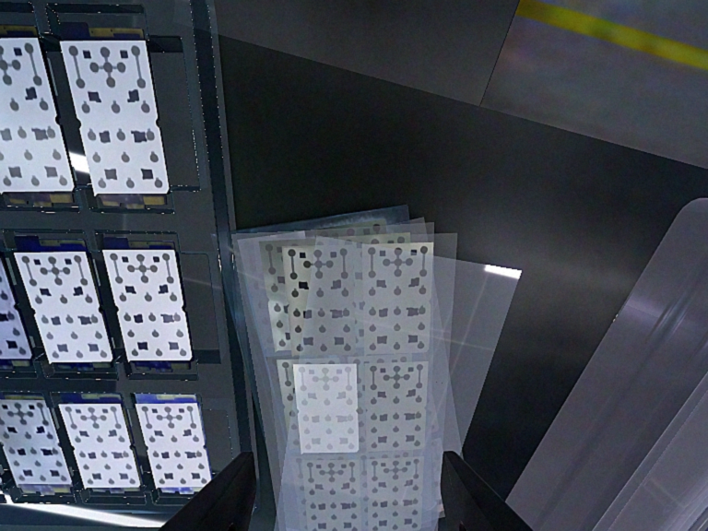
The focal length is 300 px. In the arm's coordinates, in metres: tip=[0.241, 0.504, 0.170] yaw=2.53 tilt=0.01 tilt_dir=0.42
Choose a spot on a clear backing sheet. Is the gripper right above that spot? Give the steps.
Clear backing sheet: at (350, 409)
Where the gripper would land: (352, 309)
Gap right in the picture ≈ 0.000 m
Gap up in the picture ≈ -0.076 m
Picture right, in the arm's axes = (cos(yaw), sin(yaw)) = (cos(2.53), sin(2.53)) = (-0.819, 0.574)
Picture up, in the arm's axes = (-sin(yaw), cos(yaw)) = (-0.574, -0.819)
Move = gap right × picture right + gap up × picture up = 0.000 × (-0.819, 0.574) + (-0.076) × (-0.574, -0.819) = (0.044, 0.062) m
Goal = tip + move = (0.241, 0.504) + (0.044, 0.062) = (0.285, 0.566) m
Distance to move = √(0.044² + 0.062²) = 0.076 m
Lined up (within 0.02 m)? 0.076 ≥ 0.02, so no
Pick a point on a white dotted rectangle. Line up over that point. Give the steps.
White dotted rectangle: at (130, 143)
Where the gripper would land: (352, 309)
Gap right in the picture ≈ -0.124 m
Gap up in the picture ≈ 0.099 m
Picture right, in the arm's axes = (cos(yaw), sin(yaw)) = (cos(2.53), sin(2.53)) = (-0.819, 0.574)
Picture up, in the arm's axes = (-sin(yaw), cos(yaw)) = (-0.574, -0.819)
Move = gap right × picture right + gap up × picture up = -0.124 × (-0.819, 0.574) + 0.099 × (-0.574, -0.819) = (0.045, -0.152) m
Goal = tip + move = (0.241, 0.504) + (0.045, -0.152) = (0.286, 0.352) m
Distance to move = √(0.045² + (-0.152)²) = 0.159 m
Lined up before moving (within 0.02 m)? 0.159 ≥ 0.02, so no
